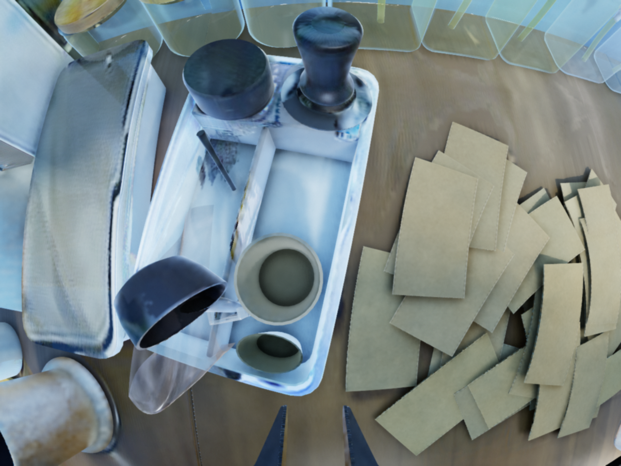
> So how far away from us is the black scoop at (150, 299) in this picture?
~9.6 cm
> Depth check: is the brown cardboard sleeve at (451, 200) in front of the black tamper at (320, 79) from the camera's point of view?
no
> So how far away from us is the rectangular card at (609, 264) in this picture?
~22.7 cm
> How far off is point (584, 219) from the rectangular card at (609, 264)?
~5.9 cm
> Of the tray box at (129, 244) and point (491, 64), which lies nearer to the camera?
the tray box at (129, 244)
